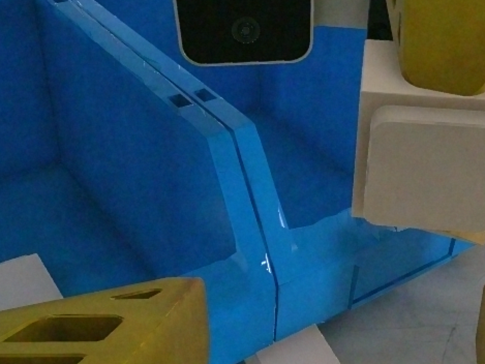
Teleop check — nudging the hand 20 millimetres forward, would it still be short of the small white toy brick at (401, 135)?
yes
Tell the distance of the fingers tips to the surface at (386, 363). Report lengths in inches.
Around 8.8 inches to the surface at (386, 363).
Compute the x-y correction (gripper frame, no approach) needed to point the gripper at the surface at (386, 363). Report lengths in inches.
Aligning the claw with the surface at (386, 363) in the gripper's frame takes 1.2 inches right and 5.9 inches down.
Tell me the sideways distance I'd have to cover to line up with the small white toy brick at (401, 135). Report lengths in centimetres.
1.2 centimetres right.
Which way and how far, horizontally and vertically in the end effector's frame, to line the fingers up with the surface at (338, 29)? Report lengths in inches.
It's 0.5 inches right and 1.3 inches down in the gripper's frame.
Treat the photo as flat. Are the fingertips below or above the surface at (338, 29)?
The fingertips appear below the surface at (338, 29) in the photo.
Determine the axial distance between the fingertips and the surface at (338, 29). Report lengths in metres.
0.332 metres more.
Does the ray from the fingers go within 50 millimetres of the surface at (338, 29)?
yes
